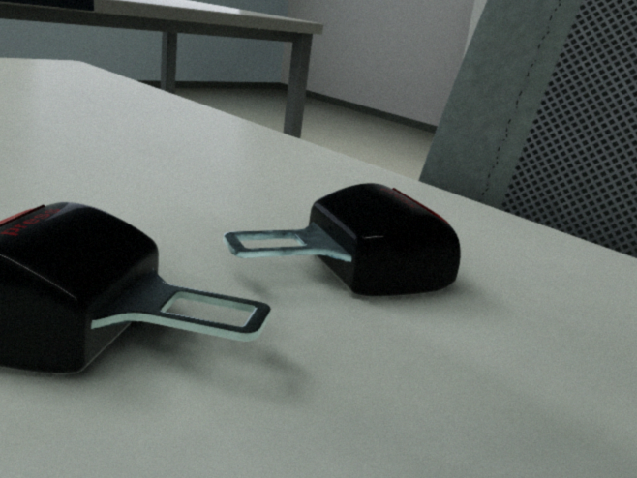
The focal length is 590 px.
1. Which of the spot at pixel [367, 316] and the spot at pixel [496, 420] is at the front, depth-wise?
The spot at pixel [496, 420] is nearer.
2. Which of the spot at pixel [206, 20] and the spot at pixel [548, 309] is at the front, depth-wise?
The spot at pixel [548, 309] is nearer.
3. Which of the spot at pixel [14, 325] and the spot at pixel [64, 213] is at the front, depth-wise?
The spot at pixel [14, 325] is nearer.
